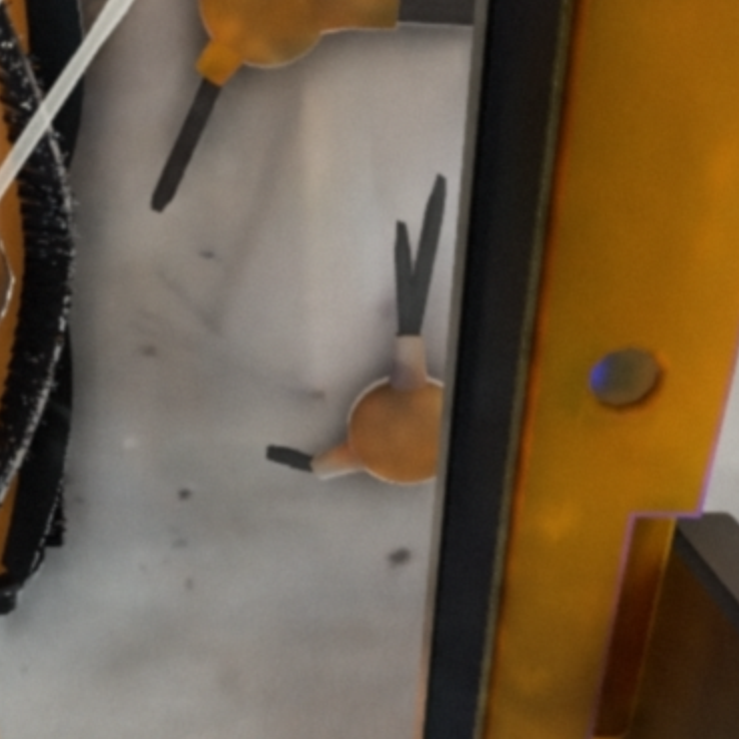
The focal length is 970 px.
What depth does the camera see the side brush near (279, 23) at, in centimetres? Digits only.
18.6
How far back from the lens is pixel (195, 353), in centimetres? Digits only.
23.1
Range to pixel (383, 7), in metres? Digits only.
0.186
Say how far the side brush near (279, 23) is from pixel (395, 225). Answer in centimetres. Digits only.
5.2
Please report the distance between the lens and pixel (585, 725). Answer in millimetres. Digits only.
78
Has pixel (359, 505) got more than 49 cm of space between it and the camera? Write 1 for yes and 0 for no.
0
